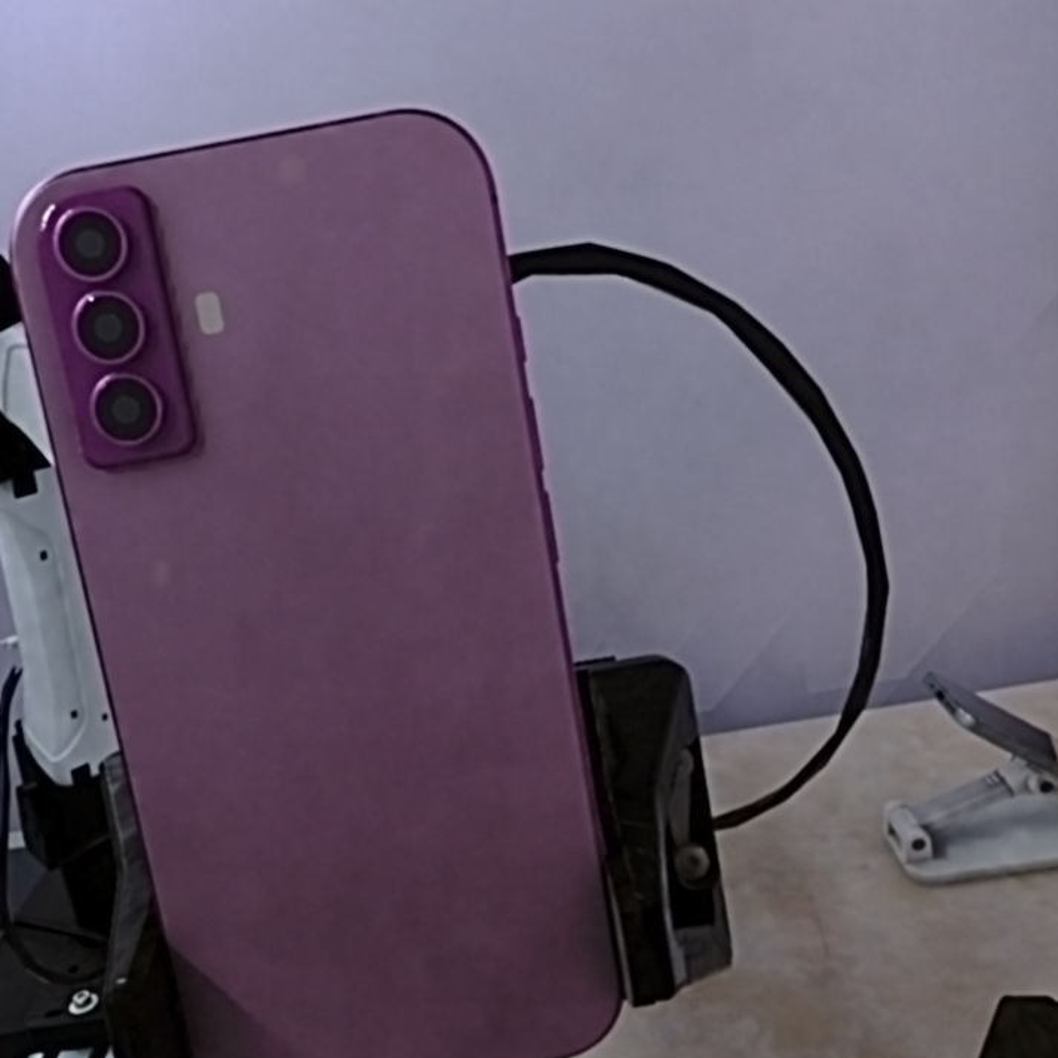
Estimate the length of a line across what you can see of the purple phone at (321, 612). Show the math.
Physical size ≈ 7.1 cm
Opposite edges: (97, 654), (557, 570)
Size in the image = √((557 - 97)² + (654 - 570)²) = 468 px
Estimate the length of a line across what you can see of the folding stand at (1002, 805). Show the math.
Physical size ≈ 6.0 cm
Opposite edges: (997, 768), (1011, 872)
Size in the image = √((1011 - 997)² + (872 - 768)²) = 105 px
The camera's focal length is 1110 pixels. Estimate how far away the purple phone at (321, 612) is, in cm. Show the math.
Depth = focal length · physical size / size in the image = 1110 · 7.1 / 468 = 16.8 cm
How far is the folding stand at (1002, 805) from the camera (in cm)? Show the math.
Depth = focal length · physical size / size in the image = 1110 · 6.0 / 105 = 63.4 cm
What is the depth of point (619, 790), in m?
0.191
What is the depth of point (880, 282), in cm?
78.8
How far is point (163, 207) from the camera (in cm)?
15.9
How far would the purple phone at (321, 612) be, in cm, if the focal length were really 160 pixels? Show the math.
Depth = focal length · physical size / size in the image = 160 · 7.1 / 468 = 2.4 cm
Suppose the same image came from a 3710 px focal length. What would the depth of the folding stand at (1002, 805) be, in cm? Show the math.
Depth = focal length · physical size / size in the image = 3710 · 6.0 / 105 = 212.0 cm
